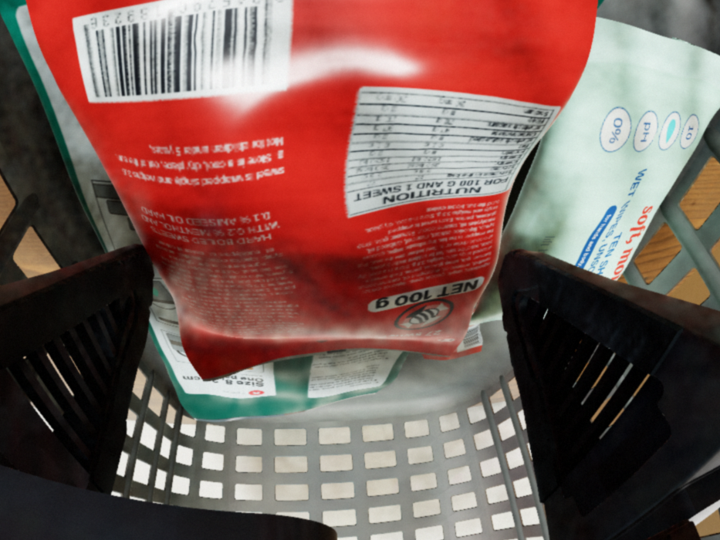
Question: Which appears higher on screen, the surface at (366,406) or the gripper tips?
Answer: In the frame, the gripper tips appear higher than the surface at (366,406).

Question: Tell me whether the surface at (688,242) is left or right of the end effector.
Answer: To grasp the surface at (688,242), the jaws have to slide right.

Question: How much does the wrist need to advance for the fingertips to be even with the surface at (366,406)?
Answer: The approach-axis offset between the TCP and the surface at (366,406) is 11.0 centimeters.

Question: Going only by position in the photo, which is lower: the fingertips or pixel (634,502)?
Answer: In the photo, pixel (634,502) appears lower than the fingertips.

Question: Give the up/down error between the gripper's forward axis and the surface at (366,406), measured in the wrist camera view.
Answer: To line the gripper up with the surface at (366,406) in its own frame, it must move 22.3 centimeters down.

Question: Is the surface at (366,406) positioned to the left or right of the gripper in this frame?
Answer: Relative to my fingers, the surface at (366,406) is on my right.

